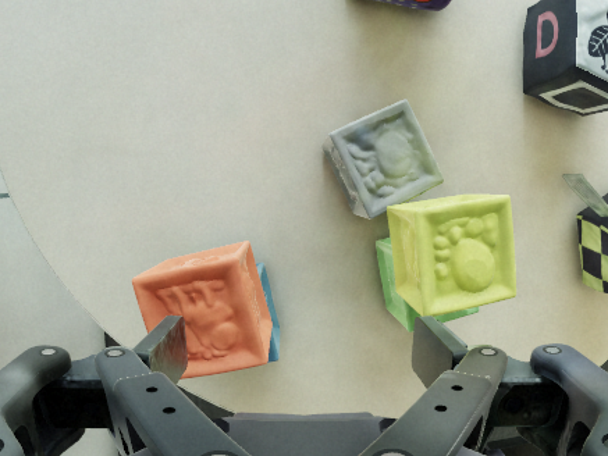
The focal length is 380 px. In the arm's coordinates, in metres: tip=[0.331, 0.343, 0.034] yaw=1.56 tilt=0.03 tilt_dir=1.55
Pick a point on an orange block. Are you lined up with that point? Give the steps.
Orange block: at (216, 321)
Spot straight below the gripper: (292, 266)
Gap right in the picture ≈ -0.038 m
Gap up in the picture ≈ -0.004 m
Picture right, in the arm's axes = (cos(yaw), sin(yaw)) = (cos(1.56), sin(1.56)) = (0.011, 1.000)
Picture up, in the arm's axes = (-sin(yaw), cos(yaw)) = (-1.000, 0.011)
Move = gap right * picture right + gap up * picture up = -0.038 * (0.011, 1.000) + (-0.004) * (-1.000, 0.011) = (0.004, -0.038) m
New position = tip + move = (0.331, 0.343) + (0.004, -0.038) = (0.335, 0.305) m
Length of the move = sqrt(0.004^2 + (-0.038)^2) = 0.038 m
Lined up (within 0.02 m)? 0.038 >= 0.02, so no
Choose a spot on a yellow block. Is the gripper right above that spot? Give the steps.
Yellow block: at (437, 249)
Spot straight below the gripper: (292, 266)
Gap right in the picture ≈ 0.068 m
Gap up in the picture ≈ 0.028 m
Picture right, in the arm's axes = (cos(yaw), sin(yaw)) = (cos(1.56), sin(1.56)) = (0.011, 1.000)
Picture up, in the arm's axes = (-sin(yaw), cos(yaw)) = (-1.000, 0.011)
Move = gap right * picture right + gap up * picture up = 0.068 * (0.011, 1.000) + 0.028 * (-1.000, 0.011) = (-0.027, 0.068) m
New position = tip + move = (0.331, 0.343) + (-0.027, 0.068) = (0.304, 0.411) m
Length of the move = sqrt((-0.027)^2 + 0.068^2) = 0.073 m
Lined up (within 0.02 m)? 0.073 >= 0.02, so no
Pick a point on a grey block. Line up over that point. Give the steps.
Grey block: at (393, 156)
Spot straight below the gripper: (292, 266)
Gap right in the picture ≈ 0.059 m
Gap up in the picture ≈ 0.077 m
Picture right, in the arm's axes = (cos(yaw), sin(yaw)) = (cos(1.56), sin(1.56)) = (0.011, 1.000)
Picture up, in the arm's axes = (-sin(yaw), cos(yaw)) = (-1.000, 0.011)
Move = gap right * picture right + gap up * picture up = 0.059 * (0.011, 1.000) + 0.077 * (-1.000, 0.011) = (-0.076, 0.060) m
New position = tip + move = (0.331, 0.343) + (-0.076, 0.060) = (0.255, 0.403) m
Length of the move = sqrt((-0.076)^2 + 0.060^2) = 0.097 m
Lined up to begin with (within 0.02 m)? 0.097 >= 0.02, so no
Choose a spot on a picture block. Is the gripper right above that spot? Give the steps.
Picture block: at (600, 41)
Spot straight below the gripper: (292, 266)
Gap right in the picture ≈ 0.222 m
Gap up in the picture ≈ 0.165 m
Picture right, in the arm's axes = (cos(yaw), sin(yaw)) = (cos(1.56), sin(1.56)) = (0.011, 1.000)
Picture up, in the arm's axes = (-sin(yaw), cos(yaw)) = (-1.000, 0.011)
Move = gap right * picture right + gap up * picture up = 0.222 * (0.011, 1.000) + 0.165 * (-1.000, 0.011) = (-0.163, 0.224) m
New position = tip + move = (0.331, 0.343) + (-0.163, 0.224) = (0.168, 0.567) m
Length of the move = sqrt((-0.163)^2 + 0.224^2) = 0.277 m
Lined up (within 0.02 m)? 0.277 >= 0.02, so no
